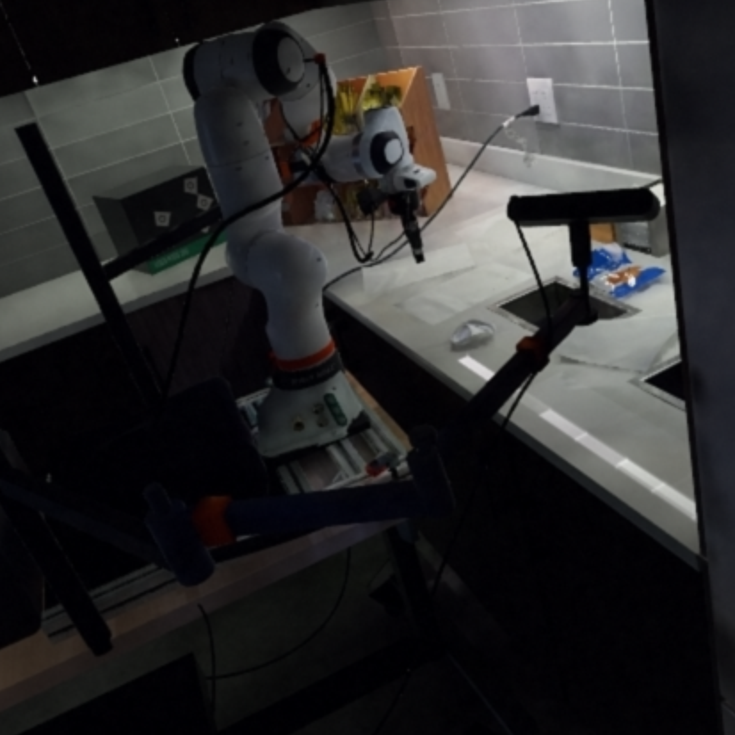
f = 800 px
Going by depth from the camera, is the point at (242, 392) the nearer one relative to the point at (266, 184)? Answer: no
Which is closest to the camera between the point at (18, 75) and the point at (306, 353)? Answer in a sentence. Answer: The point at (306, 353) is nearer.
How far back from the lens is the point at (292, 43)? Tell me briefly. Answer: 4.3 feet.
Distance from the point at (18, 75) to the point at (306, 353)? Tell me briefly. Answer: About 4.8 feet apart.
What's the range from the camera to the point at (545, 620)? Tell me briefly. Answer: 5.1 feet from the camera.
distance from the point at (545, 730) to the point at (266, 184)? Tell me briefly. Answer: Roughly 4.3 feet in a straight line.
depth from camera for the point at (545, 730)
Tell me briefly. Answer: Close to 5.7 feet.
